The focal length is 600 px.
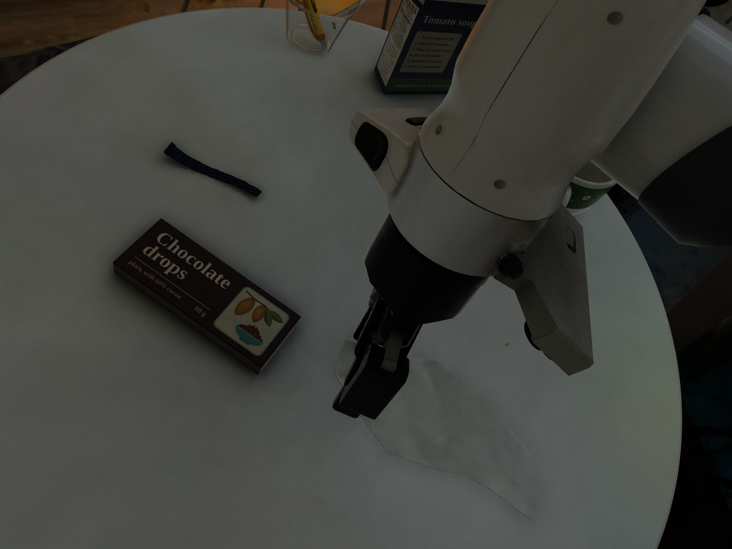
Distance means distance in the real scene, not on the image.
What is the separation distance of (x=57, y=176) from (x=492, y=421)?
0.448m

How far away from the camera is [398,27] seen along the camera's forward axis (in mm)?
676

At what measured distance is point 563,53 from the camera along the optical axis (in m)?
0.249

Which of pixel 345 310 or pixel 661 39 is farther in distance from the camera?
pixel 345 310

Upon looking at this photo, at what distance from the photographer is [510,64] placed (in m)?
0.263

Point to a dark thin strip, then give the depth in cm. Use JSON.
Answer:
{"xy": [217, 174], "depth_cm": 60.6}

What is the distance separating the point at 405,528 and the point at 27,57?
36.07 inches

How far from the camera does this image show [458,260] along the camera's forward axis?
329mm

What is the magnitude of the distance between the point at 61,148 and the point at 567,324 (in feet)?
1.592

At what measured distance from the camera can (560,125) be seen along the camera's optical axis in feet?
0.877

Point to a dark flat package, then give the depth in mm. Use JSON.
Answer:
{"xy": [165, 278], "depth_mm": 518}

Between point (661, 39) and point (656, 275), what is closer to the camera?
point (661, 39)

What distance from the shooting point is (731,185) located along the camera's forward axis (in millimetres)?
292

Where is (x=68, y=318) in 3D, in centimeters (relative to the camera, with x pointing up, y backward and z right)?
(-3.7, -49.7, -24.6)

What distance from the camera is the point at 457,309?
1.249 feet

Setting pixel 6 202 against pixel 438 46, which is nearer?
pixel 6 202

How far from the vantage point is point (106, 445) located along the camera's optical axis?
461 millimetres

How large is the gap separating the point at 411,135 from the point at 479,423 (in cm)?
26.6

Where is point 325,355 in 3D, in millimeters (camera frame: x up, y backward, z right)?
(-74, -550, -37)
